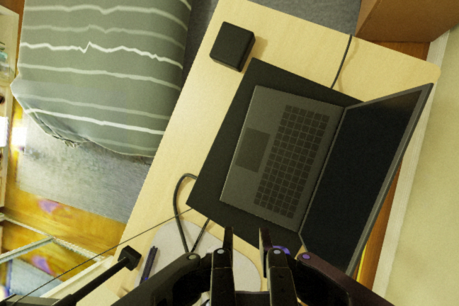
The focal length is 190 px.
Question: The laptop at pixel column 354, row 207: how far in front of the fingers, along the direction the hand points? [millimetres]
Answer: Looks like 129 mm.

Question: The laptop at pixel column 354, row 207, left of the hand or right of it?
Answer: Right, I think.

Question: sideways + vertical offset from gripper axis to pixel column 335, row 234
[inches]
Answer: Aligning the claw with pixel column 335, row 234 in the tool frame takes 6.3 in to the right and 2.9 in down.

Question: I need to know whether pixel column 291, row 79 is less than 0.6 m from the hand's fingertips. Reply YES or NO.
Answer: YES

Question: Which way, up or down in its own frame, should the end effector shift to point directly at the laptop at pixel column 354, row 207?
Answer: Shift down.

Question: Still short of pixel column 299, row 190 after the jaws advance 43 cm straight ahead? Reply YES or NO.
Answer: NO

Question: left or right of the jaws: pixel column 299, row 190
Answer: From what I can see, right.

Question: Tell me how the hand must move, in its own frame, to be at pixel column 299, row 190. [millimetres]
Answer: It's 150 mm to the right, 39 mm down and 322 mm forward.

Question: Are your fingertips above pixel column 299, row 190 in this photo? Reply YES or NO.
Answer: NO.

